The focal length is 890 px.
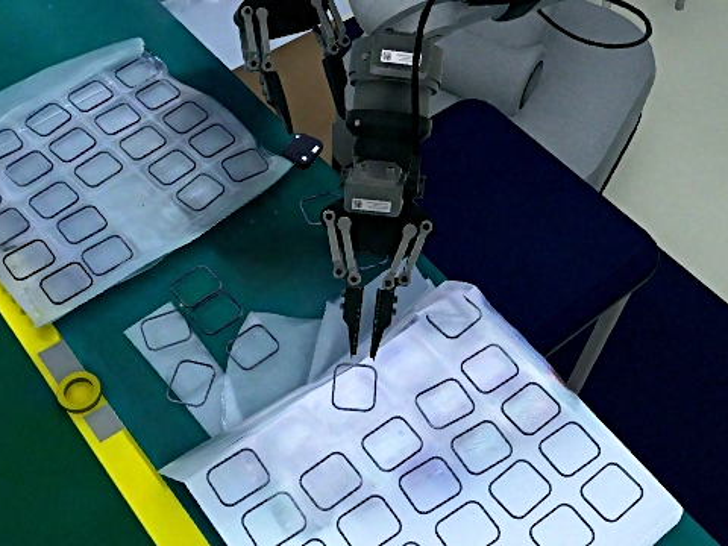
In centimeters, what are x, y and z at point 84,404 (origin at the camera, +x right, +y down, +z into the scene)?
(-24.5, 11.5, 77.2)

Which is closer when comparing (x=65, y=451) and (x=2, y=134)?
(x=65, y=451)

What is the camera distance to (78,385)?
2.596 ft

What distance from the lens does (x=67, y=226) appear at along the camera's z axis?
0.874 m

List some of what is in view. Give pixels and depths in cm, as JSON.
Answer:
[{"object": "white rectangular sheet", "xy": [132, 194], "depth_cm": 90.1}, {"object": "white paper strip", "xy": [193, 348], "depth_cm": 81.6}]

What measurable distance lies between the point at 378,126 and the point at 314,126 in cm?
70.1

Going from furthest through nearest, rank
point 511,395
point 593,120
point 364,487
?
point 593,120 → point 511,395 → point 364,487

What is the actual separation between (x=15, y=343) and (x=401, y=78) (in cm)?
43.1

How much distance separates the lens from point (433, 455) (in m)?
0.712

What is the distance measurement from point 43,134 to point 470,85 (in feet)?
3.090

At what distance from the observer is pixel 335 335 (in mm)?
809

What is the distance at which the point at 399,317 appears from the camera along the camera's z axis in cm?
83.1

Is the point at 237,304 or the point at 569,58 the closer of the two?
the point at 237,304

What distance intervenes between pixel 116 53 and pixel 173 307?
1.125ft

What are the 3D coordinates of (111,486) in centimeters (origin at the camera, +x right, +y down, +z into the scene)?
(-21.2, 17.9, 74.1)

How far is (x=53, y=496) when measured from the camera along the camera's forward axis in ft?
2.407

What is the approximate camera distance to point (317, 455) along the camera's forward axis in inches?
27.86

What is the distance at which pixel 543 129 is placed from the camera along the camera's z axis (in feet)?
5.538
